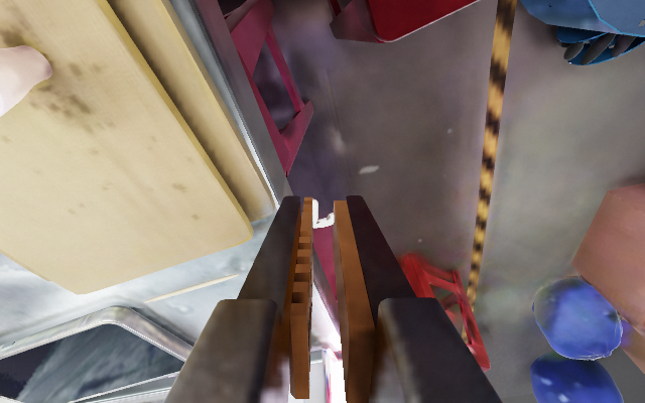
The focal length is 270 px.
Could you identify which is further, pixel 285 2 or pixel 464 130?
pixel 464 130

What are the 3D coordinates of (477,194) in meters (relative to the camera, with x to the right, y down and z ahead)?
(0.647, -0.027, 1.150)

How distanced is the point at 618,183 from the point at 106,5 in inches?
66.72

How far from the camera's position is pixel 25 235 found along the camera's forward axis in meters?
0.122

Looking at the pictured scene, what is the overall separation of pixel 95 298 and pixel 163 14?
174 millimetres

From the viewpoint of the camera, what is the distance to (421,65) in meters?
0.832

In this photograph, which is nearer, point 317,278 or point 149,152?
point 149,152

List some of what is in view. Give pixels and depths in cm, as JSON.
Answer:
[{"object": "red stool", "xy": [416, 272], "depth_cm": 127.2}]

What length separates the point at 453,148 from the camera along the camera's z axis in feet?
3.314

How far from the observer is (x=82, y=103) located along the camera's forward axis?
0.288 feet

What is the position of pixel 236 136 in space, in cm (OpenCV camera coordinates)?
(-3.3, -2.5, 10.5)

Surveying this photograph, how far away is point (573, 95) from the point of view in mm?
915

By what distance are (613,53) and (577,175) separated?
61.0 cm

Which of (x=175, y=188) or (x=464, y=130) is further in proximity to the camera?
(x=464, y=130)

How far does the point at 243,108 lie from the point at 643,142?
1.568 m

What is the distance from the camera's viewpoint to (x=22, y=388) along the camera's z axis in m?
0.214

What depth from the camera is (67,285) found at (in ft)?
0.472

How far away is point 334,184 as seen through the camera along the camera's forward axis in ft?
3.535
